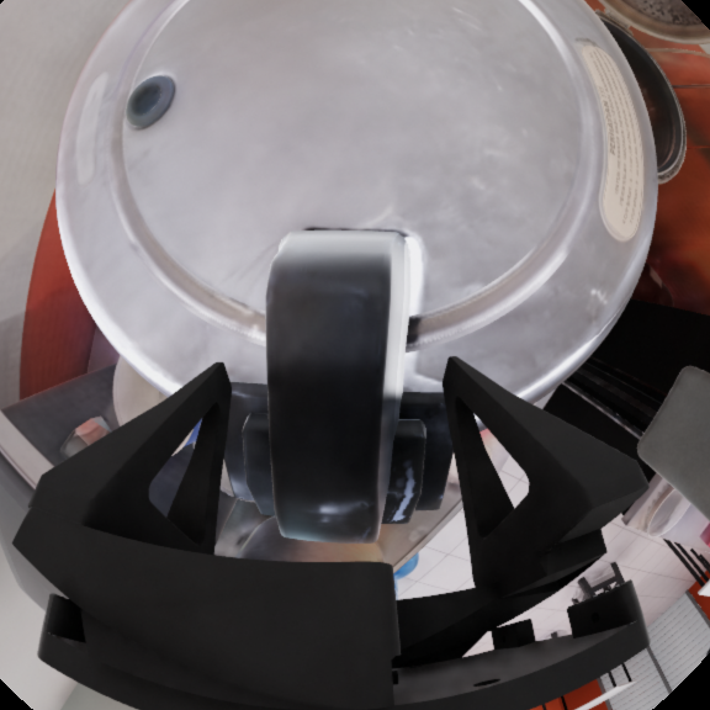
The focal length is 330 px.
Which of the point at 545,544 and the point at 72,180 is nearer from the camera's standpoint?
the point at 545,544

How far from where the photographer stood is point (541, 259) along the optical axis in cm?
12.9

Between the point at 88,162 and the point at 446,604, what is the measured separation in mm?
249

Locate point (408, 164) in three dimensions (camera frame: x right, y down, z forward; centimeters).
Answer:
(2.3, -7.7, 11.9)

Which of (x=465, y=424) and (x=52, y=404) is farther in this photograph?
(x=52, y=404)

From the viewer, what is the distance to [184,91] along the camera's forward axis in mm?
109

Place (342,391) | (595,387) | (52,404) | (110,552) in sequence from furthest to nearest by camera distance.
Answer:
(595,387) > (52,404) > (342,391) > (110,552)

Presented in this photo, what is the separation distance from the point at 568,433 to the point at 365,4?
7.58 inches

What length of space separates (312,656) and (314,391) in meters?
0.07

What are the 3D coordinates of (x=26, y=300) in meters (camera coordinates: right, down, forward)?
(-0.481, -0.074, 0.310)

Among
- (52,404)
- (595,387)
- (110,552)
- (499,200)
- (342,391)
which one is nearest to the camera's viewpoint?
(110,552)

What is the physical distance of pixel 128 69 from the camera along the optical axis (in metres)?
0.10

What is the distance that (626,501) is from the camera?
47 millimetres

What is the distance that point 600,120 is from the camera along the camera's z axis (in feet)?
0.35

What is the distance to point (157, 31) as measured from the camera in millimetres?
97

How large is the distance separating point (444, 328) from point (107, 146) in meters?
0.20

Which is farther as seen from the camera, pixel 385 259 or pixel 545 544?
pixel 385 259

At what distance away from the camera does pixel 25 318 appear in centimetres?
32.1

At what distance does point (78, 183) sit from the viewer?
0.402ft

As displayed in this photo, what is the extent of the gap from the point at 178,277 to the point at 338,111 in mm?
104

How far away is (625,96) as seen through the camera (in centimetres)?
10.0

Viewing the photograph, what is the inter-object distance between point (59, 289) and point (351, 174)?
0.54 metres

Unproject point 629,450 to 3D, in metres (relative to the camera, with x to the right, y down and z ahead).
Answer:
(0.769, 0.275, 0.681)
